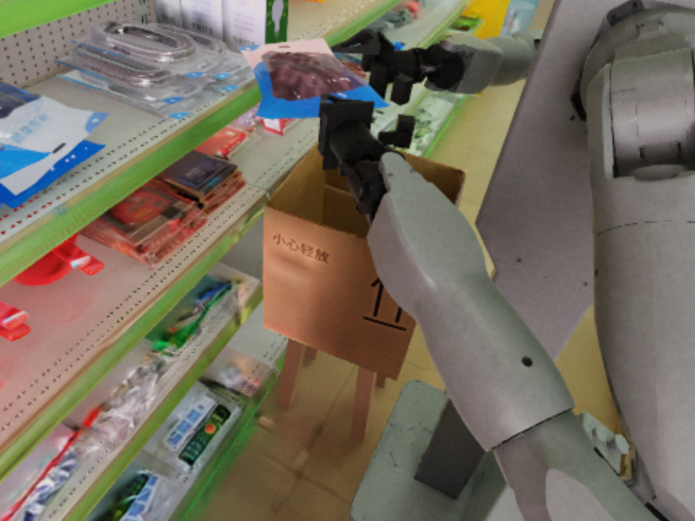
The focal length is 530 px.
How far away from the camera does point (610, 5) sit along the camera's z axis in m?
0.62

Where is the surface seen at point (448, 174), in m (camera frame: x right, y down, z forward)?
(0.275, -0.240, 1.453)

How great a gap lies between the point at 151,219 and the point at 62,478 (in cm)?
55.1

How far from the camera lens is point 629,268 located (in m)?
0.48

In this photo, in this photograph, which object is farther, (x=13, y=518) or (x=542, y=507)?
(x=13, y=518)

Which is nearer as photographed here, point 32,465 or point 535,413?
point 535,413

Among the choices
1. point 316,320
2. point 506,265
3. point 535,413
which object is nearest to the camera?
point 535,413

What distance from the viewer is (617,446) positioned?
1.15m

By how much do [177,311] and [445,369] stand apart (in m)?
1.01

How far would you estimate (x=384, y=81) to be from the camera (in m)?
0.91

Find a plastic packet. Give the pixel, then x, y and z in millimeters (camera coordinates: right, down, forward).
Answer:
(293,93), at (-83, -255, 782)

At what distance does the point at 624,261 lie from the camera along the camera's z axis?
1.594 feet

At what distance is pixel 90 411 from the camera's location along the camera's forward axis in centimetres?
115.0

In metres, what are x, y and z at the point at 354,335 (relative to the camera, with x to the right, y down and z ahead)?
(0.015, 0.190, 1.376)

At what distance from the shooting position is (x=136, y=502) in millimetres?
1381

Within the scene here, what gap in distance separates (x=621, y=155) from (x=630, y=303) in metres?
0.16

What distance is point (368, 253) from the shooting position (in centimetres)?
119.1

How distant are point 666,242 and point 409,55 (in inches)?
23.16

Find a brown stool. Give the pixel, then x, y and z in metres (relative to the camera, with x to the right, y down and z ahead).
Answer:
[369, 381], at (0.065, 0.356, 1.594)
